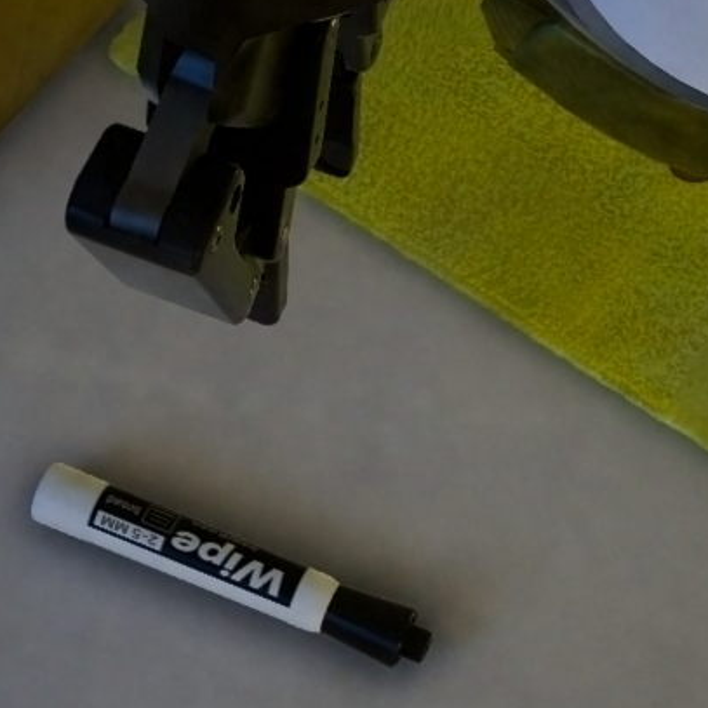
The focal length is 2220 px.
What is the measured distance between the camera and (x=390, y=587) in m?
0.656

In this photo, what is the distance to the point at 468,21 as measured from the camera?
2.458 ft

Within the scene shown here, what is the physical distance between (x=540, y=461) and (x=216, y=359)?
10.5 centimetres

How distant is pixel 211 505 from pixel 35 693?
7.7 cm

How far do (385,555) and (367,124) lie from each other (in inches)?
5.93

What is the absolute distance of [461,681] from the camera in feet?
2.112

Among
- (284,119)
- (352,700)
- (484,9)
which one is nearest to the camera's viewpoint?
(484,9)

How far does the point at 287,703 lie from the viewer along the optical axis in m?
0.638

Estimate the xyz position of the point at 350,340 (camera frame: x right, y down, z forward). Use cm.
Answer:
(-0.1, -0.4, 69.5)

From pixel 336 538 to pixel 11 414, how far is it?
10.6cm

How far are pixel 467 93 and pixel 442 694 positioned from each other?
0.208 m

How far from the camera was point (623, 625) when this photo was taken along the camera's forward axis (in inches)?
25.77

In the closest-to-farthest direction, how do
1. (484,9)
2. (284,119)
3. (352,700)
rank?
(484,9), (284,119), (352,700)

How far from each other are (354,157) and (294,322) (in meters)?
0.179

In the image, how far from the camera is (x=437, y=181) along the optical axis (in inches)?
28.31

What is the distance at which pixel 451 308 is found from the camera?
0.702m

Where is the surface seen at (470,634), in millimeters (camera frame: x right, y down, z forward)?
(34, 82, 651)

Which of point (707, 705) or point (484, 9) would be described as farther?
point (707, 705)

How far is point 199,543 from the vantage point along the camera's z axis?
2.098 feet

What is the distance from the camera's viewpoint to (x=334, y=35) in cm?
42.6

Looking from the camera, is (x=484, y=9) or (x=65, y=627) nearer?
(x=484, y=9)

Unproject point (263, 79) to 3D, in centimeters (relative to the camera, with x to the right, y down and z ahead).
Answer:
(-1.7, -5.1, 41.3)
